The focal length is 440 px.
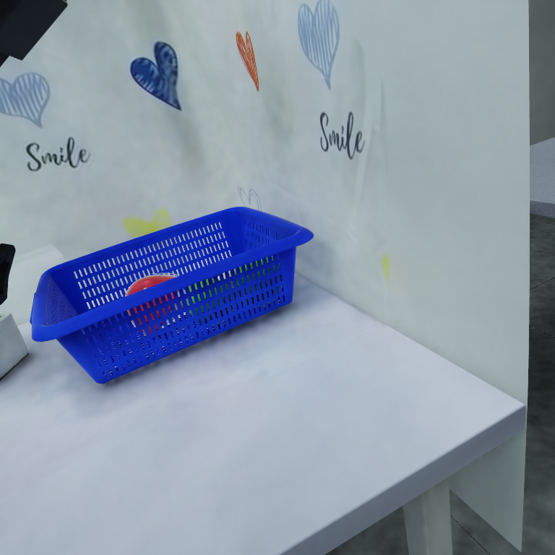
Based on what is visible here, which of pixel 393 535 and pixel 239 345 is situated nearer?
pixel 239 345

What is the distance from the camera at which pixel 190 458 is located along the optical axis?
0.398m

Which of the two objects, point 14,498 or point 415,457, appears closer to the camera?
point 415,457

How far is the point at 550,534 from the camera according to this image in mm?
988

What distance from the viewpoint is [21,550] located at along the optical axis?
0.346m

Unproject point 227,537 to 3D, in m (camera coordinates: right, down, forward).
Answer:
(-0.036, 0.188, 0.321)

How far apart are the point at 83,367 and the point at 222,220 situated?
343 millimetres

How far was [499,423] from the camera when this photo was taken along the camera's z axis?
0.370 metres

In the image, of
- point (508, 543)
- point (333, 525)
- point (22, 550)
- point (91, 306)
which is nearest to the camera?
point (333, 525)

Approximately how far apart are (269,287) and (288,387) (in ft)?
0.500

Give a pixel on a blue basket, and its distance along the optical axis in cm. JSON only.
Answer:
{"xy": [251, 243], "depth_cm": 72.1}

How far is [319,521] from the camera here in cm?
31.8

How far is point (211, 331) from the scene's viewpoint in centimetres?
56.0

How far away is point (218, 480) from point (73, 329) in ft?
0.710

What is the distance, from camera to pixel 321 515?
32.2cm

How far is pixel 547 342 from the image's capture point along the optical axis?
62.05 inches

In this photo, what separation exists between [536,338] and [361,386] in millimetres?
1452

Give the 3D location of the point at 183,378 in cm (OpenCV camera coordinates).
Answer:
(-10.9, 11.7, 51.4)
